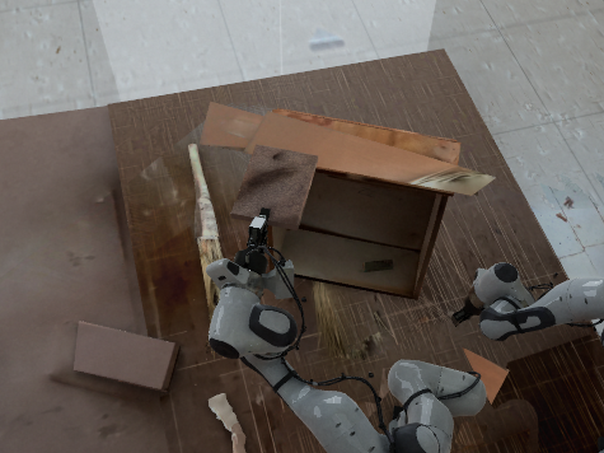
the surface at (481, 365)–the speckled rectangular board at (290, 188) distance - 0.94 m
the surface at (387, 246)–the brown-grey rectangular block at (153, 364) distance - 0.85 m
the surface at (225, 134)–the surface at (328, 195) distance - 0.47 m
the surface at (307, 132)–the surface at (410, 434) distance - 0.87 m
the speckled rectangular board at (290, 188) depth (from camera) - 1.76 m
